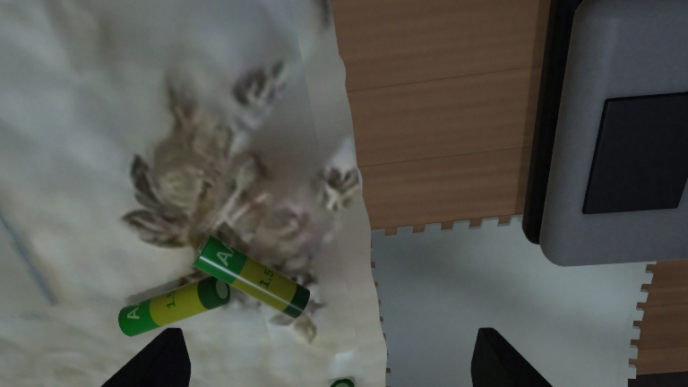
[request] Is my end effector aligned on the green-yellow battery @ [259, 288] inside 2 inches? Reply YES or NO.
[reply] NO
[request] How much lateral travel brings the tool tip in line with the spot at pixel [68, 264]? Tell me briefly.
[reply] That's 4.6 inches to the left.
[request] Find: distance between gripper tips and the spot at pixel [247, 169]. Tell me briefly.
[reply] The spot at pixel [247, 169] is 3.7 inches away.
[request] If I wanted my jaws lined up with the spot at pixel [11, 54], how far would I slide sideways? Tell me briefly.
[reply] Estimate: 4.2 inches to the left.
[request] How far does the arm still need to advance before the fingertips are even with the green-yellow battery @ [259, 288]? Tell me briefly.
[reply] Around 2.9 inches forward.
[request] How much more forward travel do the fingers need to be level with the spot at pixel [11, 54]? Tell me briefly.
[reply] About 3.5 inches.
